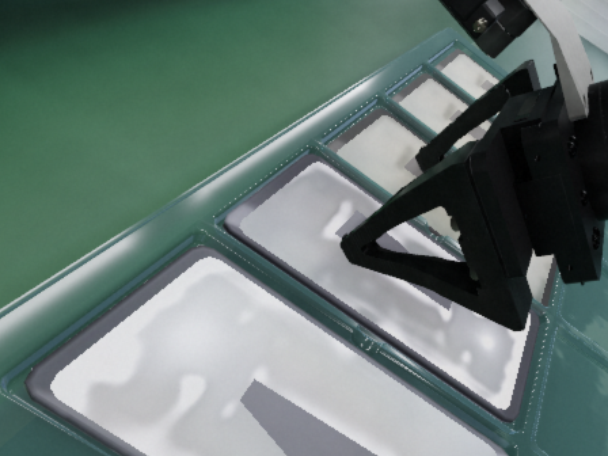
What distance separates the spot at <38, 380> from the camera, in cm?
about 19.3 centimetres
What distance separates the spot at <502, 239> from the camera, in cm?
about 15.8 centimetres
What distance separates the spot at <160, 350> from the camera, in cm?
about 21.0 centimetres
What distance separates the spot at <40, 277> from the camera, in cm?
about 22.9 centimetres
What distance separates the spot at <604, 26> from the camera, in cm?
about 78.8 centimetres
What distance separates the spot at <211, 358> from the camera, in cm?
about 21.3 centimetres
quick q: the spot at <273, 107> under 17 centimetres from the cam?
nope
